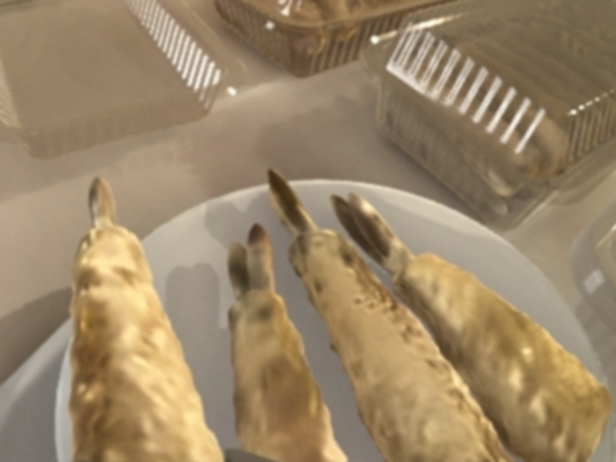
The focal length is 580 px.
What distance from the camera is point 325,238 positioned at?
155mm

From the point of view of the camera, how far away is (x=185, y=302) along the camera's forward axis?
151 millimetres

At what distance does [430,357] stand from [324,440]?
3.7 centimetres

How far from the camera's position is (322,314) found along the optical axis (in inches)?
5.67

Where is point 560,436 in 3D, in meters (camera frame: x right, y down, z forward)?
(0.061, 0.047, 0.123)

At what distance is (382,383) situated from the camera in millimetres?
126

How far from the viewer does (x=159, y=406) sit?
0.305 feet

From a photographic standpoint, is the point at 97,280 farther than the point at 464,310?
No

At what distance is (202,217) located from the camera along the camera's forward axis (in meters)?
0.171

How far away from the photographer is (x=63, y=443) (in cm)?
11.9

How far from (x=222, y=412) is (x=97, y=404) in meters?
0.046

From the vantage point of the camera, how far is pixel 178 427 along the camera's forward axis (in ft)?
0.302

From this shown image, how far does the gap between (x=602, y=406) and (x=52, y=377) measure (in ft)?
0.477

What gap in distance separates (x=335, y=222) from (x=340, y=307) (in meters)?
0.041

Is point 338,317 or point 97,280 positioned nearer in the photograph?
point 97,280

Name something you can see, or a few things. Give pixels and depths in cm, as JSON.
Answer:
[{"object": "shrimp", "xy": [531, 425], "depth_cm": 12.6}]

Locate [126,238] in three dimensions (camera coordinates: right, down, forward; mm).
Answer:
(-39, 1, 122)

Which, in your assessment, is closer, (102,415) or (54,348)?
(102,415)
